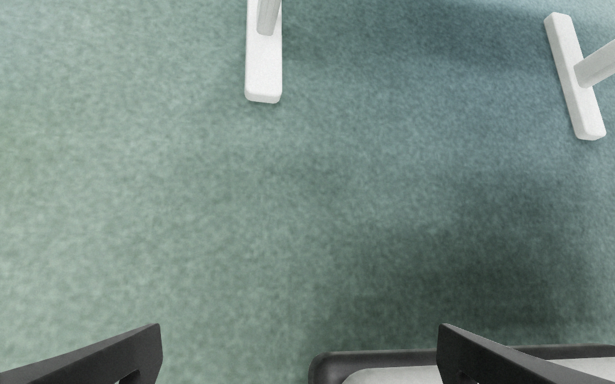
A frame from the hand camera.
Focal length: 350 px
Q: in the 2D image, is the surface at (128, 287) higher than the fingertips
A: yes
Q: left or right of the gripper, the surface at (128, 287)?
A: left
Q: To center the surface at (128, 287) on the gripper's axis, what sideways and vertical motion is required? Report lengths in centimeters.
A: 23 left and 15 down
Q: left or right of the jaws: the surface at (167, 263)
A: left
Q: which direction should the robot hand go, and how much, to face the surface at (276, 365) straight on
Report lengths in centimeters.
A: 4 left and 26 down
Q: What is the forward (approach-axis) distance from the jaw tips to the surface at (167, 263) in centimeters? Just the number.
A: 34
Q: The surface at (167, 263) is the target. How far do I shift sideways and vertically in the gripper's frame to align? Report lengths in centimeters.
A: 19 left and 12 down
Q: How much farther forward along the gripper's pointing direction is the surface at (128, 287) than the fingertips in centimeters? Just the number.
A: 32
